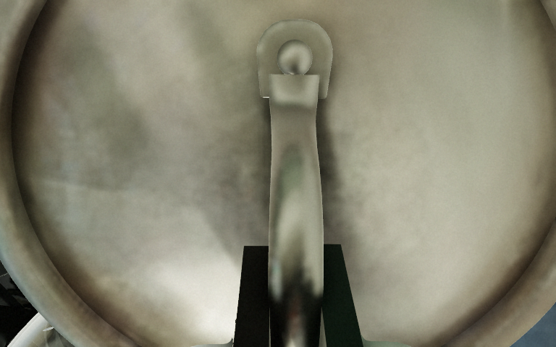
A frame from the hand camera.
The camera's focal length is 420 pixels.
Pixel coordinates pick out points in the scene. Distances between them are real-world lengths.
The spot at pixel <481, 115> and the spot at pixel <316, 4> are 55 mm apart.
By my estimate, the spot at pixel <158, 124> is 115 mm from the camera.
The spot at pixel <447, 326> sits 156 mm from the camera.
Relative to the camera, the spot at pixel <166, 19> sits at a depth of 109 mm.
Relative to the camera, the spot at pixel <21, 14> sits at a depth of 110 mm.
